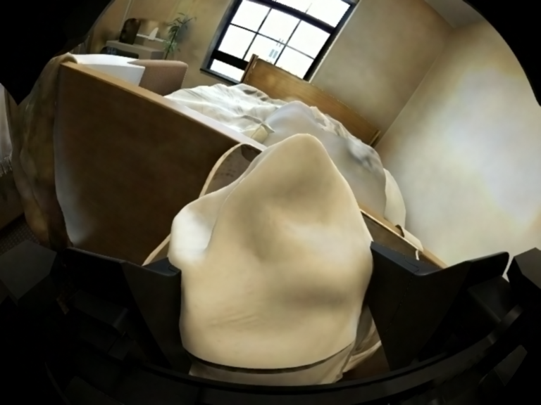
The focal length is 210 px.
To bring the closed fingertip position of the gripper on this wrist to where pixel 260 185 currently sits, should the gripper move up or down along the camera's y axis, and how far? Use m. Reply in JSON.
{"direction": "up", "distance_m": 0.028}

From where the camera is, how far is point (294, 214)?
0.07 metres

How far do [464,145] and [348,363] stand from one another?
1.46 m

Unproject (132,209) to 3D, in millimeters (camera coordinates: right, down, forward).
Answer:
(-186, 9, 234)

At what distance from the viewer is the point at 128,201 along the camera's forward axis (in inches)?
8.92

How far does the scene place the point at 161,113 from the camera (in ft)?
0.49

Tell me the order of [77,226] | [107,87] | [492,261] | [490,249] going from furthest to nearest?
[490,249] > [77,226] > [107,87] > [492,261]

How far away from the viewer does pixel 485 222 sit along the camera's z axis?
576 millimetres

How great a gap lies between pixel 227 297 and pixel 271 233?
2.4 centimetres

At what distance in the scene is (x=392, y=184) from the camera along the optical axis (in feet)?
3.52

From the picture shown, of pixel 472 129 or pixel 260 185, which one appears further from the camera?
pixel 472 129

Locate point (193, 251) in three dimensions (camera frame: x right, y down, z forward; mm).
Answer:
(-27, 17, 67)

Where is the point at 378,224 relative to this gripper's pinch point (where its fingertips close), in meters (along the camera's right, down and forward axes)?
(0.088, -0.003, 0.060)

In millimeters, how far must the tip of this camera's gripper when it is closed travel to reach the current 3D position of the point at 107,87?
230

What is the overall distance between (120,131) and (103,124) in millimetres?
31

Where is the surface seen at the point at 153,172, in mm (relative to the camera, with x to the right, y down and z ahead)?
(-123, -31, 190)

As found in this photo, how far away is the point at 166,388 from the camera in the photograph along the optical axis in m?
0.03

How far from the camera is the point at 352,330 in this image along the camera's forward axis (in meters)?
0.06

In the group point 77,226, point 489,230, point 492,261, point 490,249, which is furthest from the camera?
point 489,230

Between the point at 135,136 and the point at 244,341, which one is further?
the point at 135,136

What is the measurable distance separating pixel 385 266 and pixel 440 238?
116.8 cm

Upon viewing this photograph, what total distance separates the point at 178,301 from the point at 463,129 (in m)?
1.62

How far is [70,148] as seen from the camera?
7.89 inches

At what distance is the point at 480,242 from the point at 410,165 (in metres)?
0.94

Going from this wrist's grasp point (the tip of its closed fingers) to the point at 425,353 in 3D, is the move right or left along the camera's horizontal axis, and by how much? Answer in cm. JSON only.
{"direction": "right", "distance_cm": 4.3}

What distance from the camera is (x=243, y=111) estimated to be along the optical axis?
113.5cm

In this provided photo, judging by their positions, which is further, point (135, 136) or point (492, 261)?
point (135, 136)
